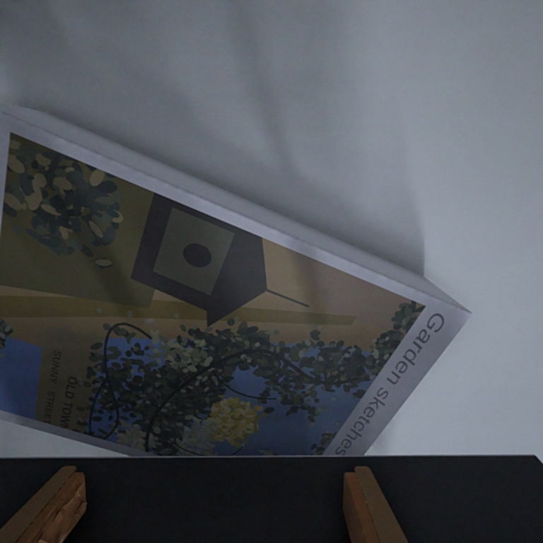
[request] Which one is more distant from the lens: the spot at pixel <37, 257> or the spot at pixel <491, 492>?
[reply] spot at pixel <37, 257>
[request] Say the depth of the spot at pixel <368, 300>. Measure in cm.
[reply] 12.7
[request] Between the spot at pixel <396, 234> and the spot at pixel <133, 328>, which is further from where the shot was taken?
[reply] spot at pixel <396, 234>
